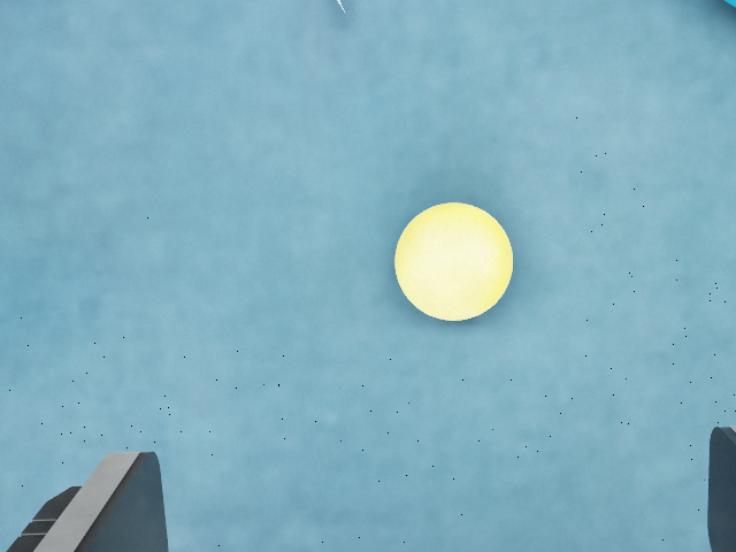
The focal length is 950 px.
The yellow ball @ (442, 253) is at a depth of 0.386 m.
The spot at pixel (676, 490) is at a depth of 0.437 m.
Relative to the camera, the spot at pixel (337, 25) sits at a depth of 0.432 m.
The depth at the spot at pixel (376, 543) is 0.450 m.
The spot at pixel (292, 17) sits 0.433 m from the camera.
Seen from the camera, the spot at pixel (612, 358) lies at a depth of 0.434 m.
The distance from the spot at pixel (342, 334) to the yellow ball @ (442, 253) is 0.080 m.
The z-distance from the camera to the spot at pixel (163, 330) is 0.450 m.
